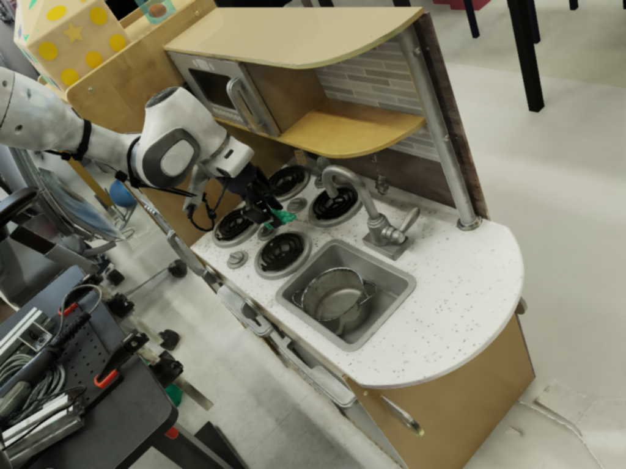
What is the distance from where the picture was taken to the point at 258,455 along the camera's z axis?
150.6 centimetres

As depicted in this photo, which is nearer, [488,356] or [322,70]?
[322,70]

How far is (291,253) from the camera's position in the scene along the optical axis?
3.687ft

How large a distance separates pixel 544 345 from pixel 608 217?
47.7 cm

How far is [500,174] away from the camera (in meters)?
1.895

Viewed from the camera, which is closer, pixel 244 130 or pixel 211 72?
pixel 211 72

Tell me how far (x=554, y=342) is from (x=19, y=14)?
1462 millimetres

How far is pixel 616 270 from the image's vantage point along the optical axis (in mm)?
1445

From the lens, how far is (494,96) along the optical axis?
88.10 inches

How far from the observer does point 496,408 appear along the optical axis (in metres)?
1.254

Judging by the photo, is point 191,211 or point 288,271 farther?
point 288,271

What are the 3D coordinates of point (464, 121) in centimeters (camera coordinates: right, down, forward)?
(62.5, -46.8, 220.6)

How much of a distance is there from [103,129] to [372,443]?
1.002 meters

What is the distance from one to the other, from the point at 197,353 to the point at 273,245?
887 mm

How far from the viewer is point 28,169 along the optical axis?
156.7cm

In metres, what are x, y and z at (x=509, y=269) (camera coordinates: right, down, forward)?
(0.327, 0.058, 0.887)

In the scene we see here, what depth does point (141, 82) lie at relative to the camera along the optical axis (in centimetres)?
114.2
